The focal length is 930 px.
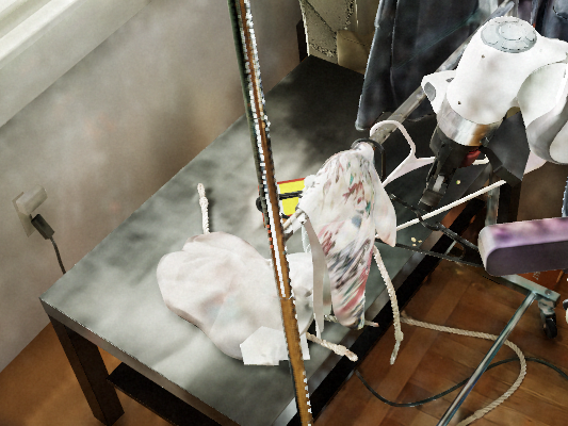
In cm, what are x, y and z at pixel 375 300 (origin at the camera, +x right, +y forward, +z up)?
(17.2, 175.1, -16.5)

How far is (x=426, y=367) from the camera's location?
7.110 ft

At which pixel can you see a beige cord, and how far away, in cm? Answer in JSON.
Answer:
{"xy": [518, 382], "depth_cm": 210.3}

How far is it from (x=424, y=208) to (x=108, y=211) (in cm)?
116.6

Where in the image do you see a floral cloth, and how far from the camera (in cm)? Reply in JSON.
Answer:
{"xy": [344, 259], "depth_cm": 146.7}

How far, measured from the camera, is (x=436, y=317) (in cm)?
226.3

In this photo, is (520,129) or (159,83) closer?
(520,129)

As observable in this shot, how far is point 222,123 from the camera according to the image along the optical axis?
271.8 centimetres

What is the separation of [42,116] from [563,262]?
157.8 cm

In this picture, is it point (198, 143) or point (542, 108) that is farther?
point (198, 143)

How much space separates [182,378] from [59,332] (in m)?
0.374

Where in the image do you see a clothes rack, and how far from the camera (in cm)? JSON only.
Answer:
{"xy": [253, 101], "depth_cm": 112.7}

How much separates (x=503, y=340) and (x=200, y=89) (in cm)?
107.4

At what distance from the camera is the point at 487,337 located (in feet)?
7.216

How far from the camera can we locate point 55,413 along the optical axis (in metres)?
2.180

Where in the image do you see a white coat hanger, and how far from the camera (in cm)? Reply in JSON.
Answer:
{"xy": [403, 167], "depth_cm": 153.2}

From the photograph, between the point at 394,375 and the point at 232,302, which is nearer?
the point at 232,302

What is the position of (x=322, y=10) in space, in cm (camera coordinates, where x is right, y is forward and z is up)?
(9.7, 234.4, 51.1)

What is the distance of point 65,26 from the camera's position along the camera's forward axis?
6.566 feet

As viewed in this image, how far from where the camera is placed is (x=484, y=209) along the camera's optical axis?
98.18 inches

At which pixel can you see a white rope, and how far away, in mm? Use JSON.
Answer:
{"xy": [393, 301], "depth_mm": 1781}

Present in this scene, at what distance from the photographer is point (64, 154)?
7.192ft
